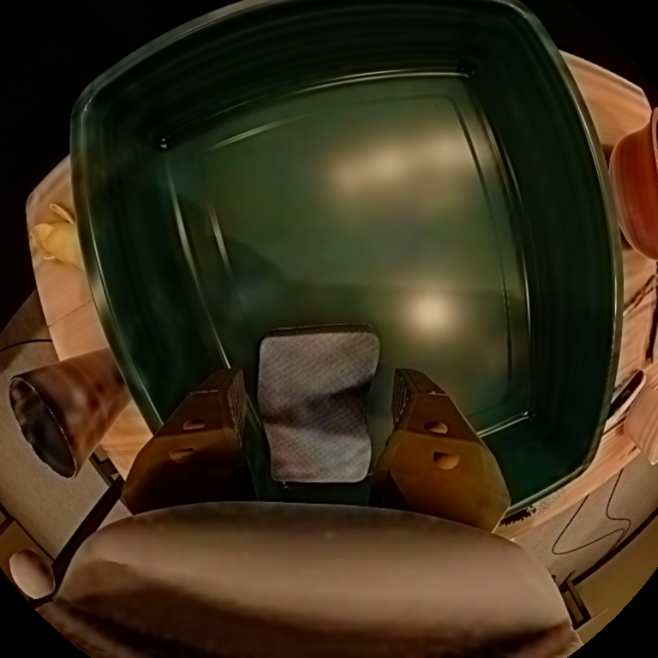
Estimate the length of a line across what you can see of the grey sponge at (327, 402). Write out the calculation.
Physical size ≈ 6.7 cm
Edges: (257, 402), (366, 402)
Size in pixels = 366 - 257 = 109 px
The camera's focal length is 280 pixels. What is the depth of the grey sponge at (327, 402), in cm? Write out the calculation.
Distance from the camera = focal length × physical size / size in pixels = 280 × 6.7 / 109 = 17.2 cm
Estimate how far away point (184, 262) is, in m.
0.164
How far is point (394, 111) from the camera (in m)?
0.140
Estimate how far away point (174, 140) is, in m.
0.144
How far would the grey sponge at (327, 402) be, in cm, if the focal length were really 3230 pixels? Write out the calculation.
Distance from the camera = focal length × physical size / size in pixels = 3230 × 6.7 / 109 = 198.5 cm
